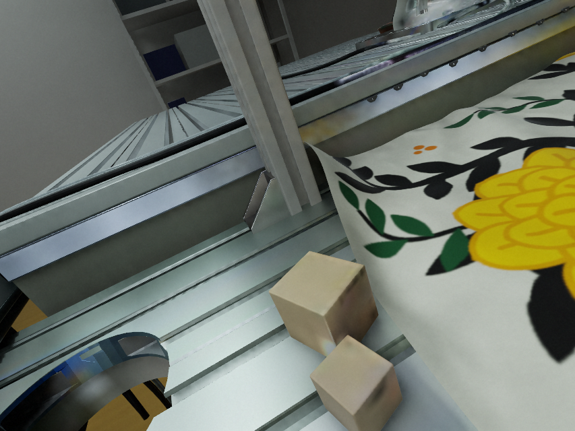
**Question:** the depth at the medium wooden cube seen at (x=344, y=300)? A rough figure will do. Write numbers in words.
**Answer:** five inches

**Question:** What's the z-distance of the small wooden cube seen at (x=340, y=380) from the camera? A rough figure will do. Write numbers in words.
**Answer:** four inches

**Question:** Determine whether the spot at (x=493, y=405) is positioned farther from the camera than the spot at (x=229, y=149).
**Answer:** no

